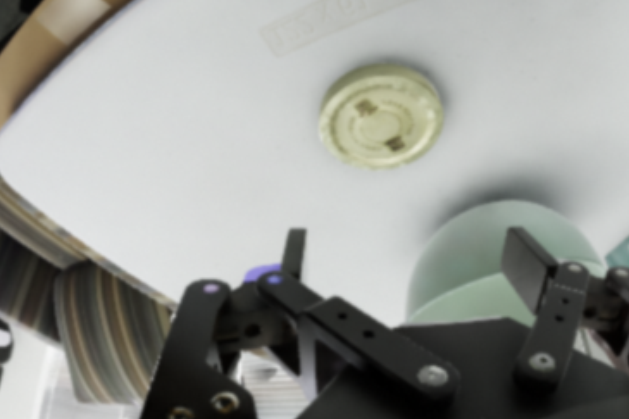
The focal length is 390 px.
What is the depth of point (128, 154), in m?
0.223
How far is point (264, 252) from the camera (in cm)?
30.9
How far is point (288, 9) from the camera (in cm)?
16.0
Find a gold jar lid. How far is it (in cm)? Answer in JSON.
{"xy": [350, 114], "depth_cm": 19.3}
